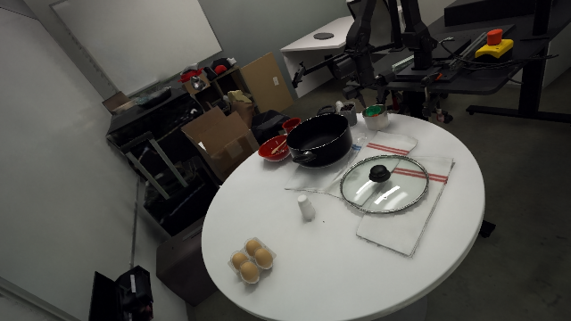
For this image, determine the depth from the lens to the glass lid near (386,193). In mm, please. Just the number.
664
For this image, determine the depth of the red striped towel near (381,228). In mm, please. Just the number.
616
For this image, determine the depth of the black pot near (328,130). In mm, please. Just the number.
1046
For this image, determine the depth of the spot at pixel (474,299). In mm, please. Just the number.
1014
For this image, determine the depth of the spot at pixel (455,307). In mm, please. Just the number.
1016
